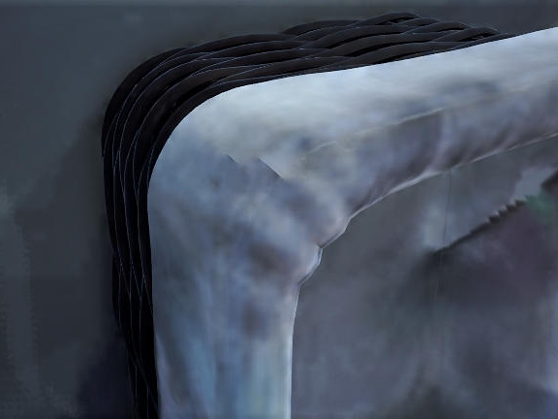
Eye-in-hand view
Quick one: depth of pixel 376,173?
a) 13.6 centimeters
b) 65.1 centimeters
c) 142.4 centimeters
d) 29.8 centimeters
a)
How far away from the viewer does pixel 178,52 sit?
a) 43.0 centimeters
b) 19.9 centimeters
b)
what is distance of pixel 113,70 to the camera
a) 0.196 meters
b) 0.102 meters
a)
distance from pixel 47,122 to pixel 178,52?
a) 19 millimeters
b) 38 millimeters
b)
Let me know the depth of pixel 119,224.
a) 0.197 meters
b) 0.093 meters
a)
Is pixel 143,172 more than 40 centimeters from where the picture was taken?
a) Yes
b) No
b)
